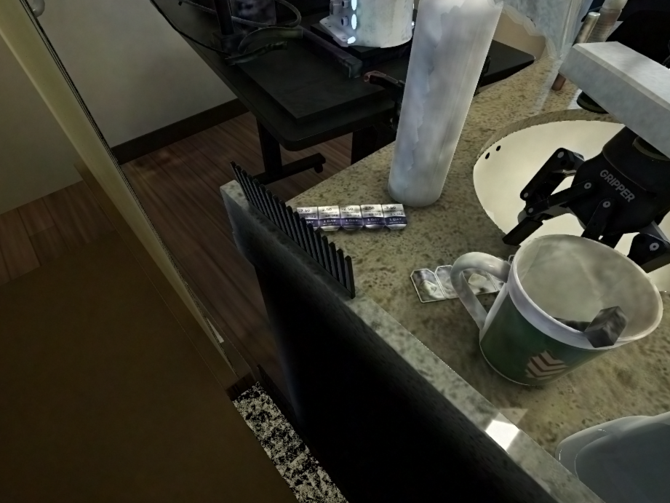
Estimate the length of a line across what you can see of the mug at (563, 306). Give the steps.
Physical size ≈ 9.6 cm
Opposite edges: (533, 238), (588, 362)
Apparent size = √((588 - 533)² + (362 - 238)²) = 136 px
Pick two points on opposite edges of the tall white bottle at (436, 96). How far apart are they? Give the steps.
Physical size ≈ 7.0 cm
Opposite edges: (405, 86), (469, 108)
Apparent size = √((469 - 405)² + (108 - 86)²) = 68 px
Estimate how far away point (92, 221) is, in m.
1.738
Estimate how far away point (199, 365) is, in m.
1.189
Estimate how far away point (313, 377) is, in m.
0.518
